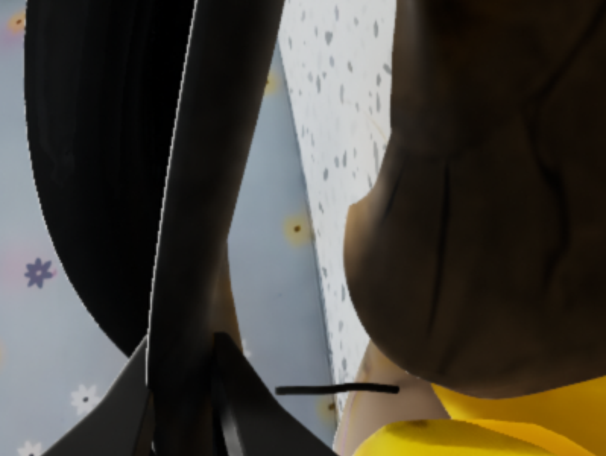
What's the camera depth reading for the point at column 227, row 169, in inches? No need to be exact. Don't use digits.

Three inches

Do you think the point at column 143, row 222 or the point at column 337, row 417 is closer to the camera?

The point at column 143, row 222

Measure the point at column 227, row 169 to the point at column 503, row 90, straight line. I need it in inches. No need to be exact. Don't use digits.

Five inches

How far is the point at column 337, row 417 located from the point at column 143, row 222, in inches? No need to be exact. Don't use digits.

Nineteen inches

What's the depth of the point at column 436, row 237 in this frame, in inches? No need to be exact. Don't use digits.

Eight inches

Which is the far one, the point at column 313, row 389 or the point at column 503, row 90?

The point at column 313, row 389

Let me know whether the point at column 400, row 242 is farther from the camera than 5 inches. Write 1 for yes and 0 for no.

1

